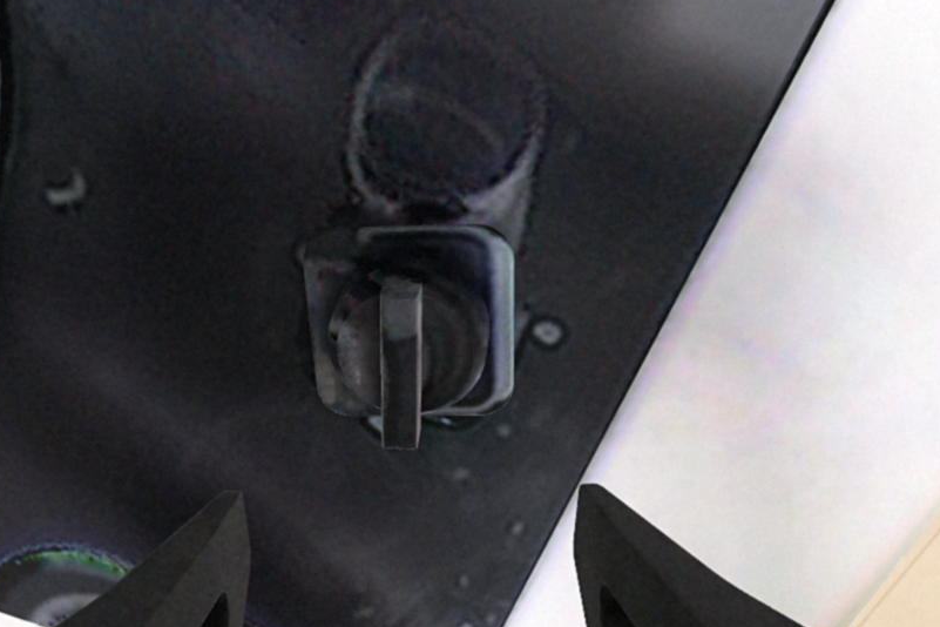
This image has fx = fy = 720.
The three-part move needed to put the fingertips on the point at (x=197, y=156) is 49 millimetres left, 36 millimetres up and 81 millimetres forward.
